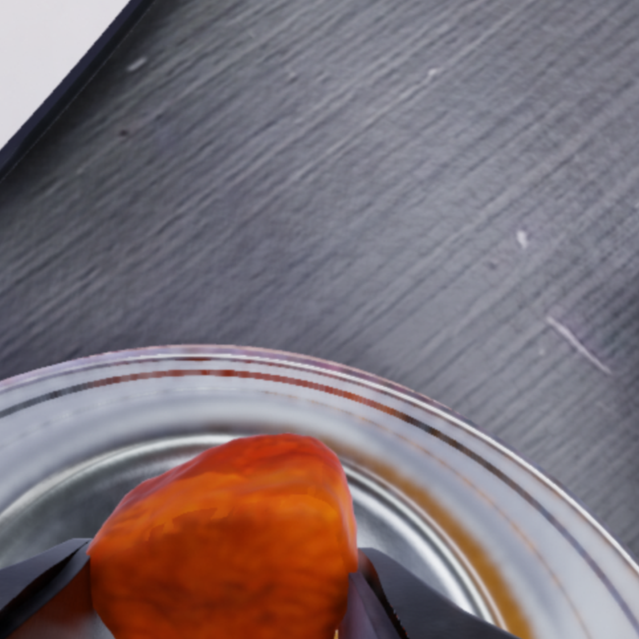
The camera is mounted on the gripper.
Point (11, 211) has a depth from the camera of 15.8 centimetres.
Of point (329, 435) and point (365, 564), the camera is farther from point (329, 435).
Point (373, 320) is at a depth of 16.1 centimetres.
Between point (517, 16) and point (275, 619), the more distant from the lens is point (517, 16).
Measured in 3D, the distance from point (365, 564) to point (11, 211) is 10.8 centimetres.
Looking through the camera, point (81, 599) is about 8.5 centimetres away.
